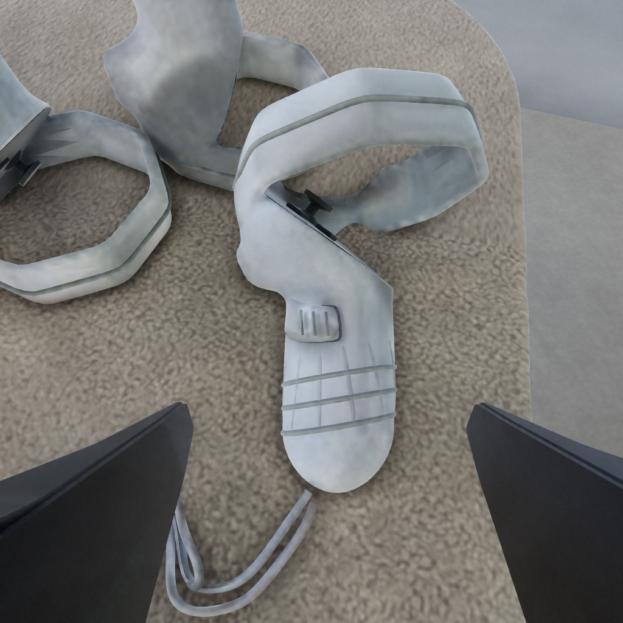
Query: Is the closest approach of the TCP's axis to the white vr controller seen at column 355, row 398 within 2 in? Reply YES or NO.
Result: YES
Query: pointing line of jaws within 1 in of the spot at pixel column 269, row 444
Reply YES or NO.
Result: NO
Query: Is the spot at pixel column 363, row 372 on the left or right of the gripper as seen in the photo?
Result: The answer is right.
Query: What forward advance puts the fingertips level with the white vr controller seen at column 355, row 398 (inches)?
Result: Around 0.8 in forward.
Query: side-to-side offset of the spot at pixel column 300, row 336 from fingertips
I need it in inches.
Result: Close to 0.3 in left.
Query: How far away from the viewer does the spot at pixel column 300, row 336 sit (inches)?
Result: Looks like 6.6 in.
